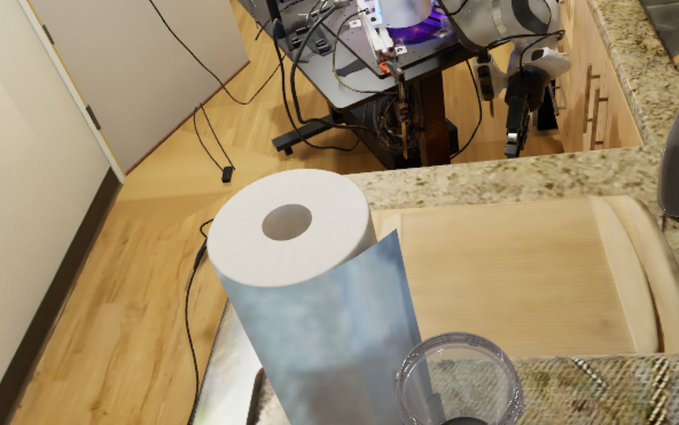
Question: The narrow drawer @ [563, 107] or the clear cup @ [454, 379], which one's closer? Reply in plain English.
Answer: The nearer one is the clear cup.

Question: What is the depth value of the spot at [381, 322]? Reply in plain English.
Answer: Maybe 55 cm.

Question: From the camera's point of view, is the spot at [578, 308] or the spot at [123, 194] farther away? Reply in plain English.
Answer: The spot at [123, 194], by depth.

